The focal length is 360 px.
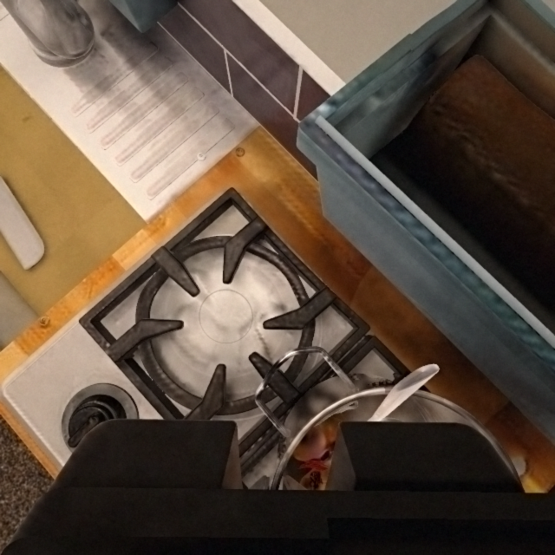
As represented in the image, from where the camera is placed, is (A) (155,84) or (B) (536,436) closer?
(B) (536,436)

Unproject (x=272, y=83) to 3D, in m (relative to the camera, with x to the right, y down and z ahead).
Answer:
(-0.003, -0.116, 0.215)

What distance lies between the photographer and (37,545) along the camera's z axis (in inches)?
1.32

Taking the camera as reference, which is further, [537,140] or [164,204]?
[164,204]

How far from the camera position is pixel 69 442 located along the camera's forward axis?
21.2 cm

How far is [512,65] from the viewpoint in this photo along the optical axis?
128 millimetres

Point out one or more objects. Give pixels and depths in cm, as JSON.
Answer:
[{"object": "knife", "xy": [25, 237], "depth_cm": 36.0}, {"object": "white spoon", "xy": [426, 371], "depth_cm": 8.8}]

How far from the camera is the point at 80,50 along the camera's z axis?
0.238 metres

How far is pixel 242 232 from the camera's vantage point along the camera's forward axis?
0.764ft

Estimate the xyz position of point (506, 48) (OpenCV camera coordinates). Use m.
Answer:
(0.080, -0.080, 0.125)

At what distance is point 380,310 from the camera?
0.851ft

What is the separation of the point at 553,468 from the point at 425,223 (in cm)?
25.6

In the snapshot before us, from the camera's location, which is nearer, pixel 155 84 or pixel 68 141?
pixel 155 84

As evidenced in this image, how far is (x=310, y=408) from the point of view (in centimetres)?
15.6

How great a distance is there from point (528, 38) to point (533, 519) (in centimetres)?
14.6

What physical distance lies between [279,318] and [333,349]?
0.144ft

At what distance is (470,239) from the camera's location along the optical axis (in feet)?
0.543

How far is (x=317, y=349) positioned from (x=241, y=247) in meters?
0.109
